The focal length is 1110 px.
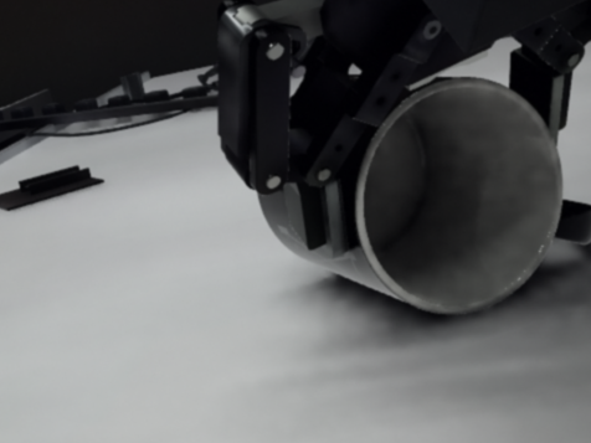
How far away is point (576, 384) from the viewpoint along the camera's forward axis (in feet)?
1.062

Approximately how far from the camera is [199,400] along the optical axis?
36.9 cm

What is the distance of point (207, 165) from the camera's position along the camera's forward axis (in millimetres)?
819

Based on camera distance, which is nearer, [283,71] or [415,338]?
[283,71]

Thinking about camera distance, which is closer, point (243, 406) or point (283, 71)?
point (283, 71)

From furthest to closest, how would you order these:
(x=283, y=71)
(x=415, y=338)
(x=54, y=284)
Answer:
(x=54, y=284) → (x=415, y=338) → (x=283, y=71)

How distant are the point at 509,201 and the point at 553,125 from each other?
0.121 feet

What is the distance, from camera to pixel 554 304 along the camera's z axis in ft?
1.281

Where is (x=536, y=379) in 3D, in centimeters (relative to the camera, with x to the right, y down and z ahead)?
(7.1, 4.7, 33.2)

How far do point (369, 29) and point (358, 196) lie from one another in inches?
2.49

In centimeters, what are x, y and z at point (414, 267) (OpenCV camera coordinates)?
(4.8, 1.8, 45.0)

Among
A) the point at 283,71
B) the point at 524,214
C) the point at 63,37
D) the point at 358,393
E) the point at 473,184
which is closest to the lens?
the point at 283,71

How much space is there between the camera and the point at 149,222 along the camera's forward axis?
2.175 feet

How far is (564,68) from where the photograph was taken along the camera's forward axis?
389 mm

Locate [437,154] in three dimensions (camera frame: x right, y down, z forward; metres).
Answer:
(0.060, -0.029, 0.476)

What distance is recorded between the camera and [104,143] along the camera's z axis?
3.497ft

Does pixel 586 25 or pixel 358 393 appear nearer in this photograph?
pixel 358 393

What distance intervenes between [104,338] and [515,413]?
20.1 centimetres

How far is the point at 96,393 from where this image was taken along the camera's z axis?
0.394 meters

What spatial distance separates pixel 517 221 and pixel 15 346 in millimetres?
215

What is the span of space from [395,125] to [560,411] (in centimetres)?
19.5

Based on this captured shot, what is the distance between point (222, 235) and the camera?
0.593 meters

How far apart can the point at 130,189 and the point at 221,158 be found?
83mm
